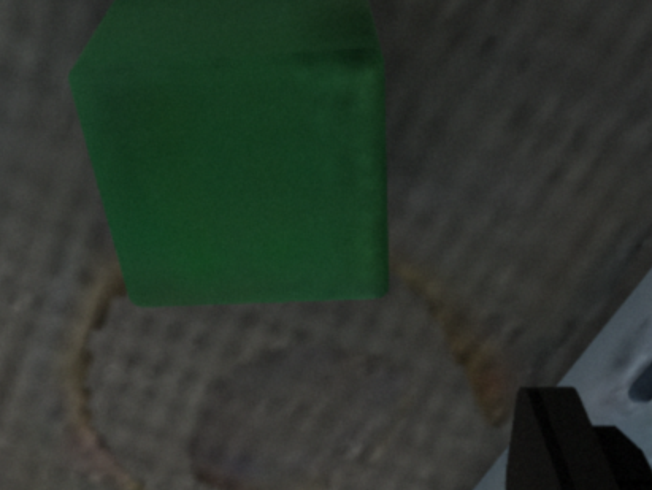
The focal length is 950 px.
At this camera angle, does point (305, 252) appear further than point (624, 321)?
No

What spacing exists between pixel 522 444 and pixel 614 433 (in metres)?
0.012

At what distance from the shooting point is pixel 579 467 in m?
0.112

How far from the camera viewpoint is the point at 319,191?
18.1 centimetres

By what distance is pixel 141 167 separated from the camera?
0.178 m

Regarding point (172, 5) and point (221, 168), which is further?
point (172, 5)

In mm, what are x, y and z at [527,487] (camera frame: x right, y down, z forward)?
(26, 32, 124)

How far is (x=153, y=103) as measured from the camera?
17.1 cm

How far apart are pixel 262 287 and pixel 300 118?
0.037 meters

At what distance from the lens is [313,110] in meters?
0.173

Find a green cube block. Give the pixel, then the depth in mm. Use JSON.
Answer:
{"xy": [292, 145], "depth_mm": 176}

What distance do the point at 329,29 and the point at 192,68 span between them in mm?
29

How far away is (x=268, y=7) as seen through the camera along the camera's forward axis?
0.196 meters

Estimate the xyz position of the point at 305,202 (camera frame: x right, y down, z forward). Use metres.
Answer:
(-0.004, -0.008, 0.182)

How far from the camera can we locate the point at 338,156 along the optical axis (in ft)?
0.582

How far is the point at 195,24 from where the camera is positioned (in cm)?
18.8

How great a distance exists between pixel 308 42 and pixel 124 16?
0.149 feet
